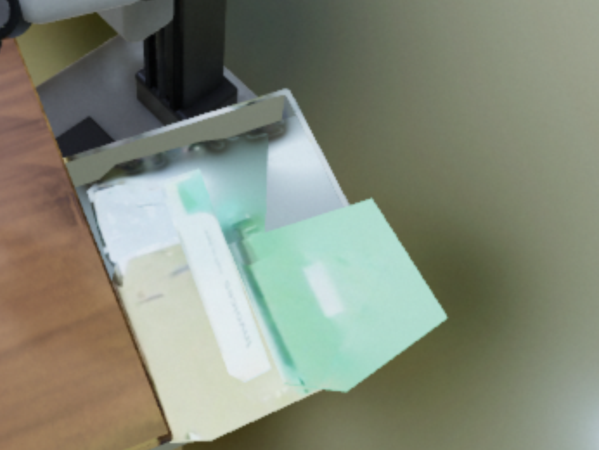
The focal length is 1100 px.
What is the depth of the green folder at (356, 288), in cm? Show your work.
Actual size ≈ 21.8 cm
Edges: (260, 328), (415, 264)
Size in the image = √((415 − 260)² + (328 − 264)²) = 168 px
Distance = focal length × actual size ÷ size in the image = 1100 × 21.8 ÷ 168 = 142.7 cm
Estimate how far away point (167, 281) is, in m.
1.36
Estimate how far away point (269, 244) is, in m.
1.41
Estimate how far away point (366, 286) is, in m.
1.39
